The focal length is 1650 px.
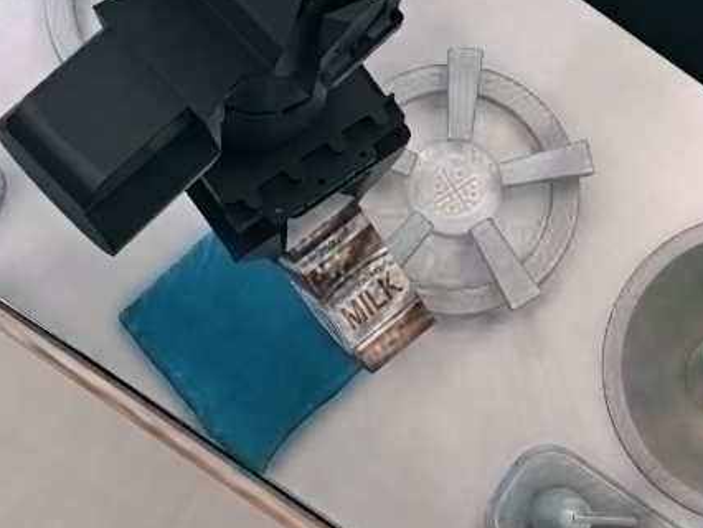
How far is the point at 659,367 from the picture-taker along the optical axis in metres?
0.872

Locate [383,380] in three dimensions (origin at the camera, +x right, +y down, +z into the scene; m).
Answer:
(0.016, 0.058, 0.817)

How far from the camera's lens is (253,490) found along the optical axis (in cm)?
50.4

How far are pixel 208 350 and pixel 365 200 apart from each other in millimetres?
108

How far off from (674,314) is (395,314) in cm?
21.0

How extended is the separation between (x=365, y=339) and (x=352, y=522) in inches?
4.89

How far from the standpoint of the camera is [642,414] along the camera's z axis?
2.791 feet

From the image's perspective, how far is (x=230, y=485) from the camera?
0.504m

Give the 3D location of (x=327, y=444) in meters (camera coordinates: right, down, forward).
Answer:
(-0.012, 0.089, 0.812)

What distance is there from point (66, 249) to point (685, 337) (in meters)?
0.328

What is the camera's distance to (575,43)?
84.4 cm

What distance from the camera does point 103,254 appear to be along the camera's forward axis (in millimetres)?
821

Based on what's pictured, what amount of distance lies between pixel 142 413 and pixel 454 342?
33.6cm

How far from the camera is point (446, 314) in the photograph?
813 mm

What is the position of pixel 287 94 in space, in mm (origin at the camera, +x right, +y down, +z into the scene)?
(-21, -58, 568)

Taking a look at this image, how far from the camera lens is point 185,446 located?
0.504 metres

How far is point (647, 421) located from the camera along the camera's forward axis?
85.2 centimetres

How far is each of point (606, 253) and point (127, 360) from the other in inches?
9.62
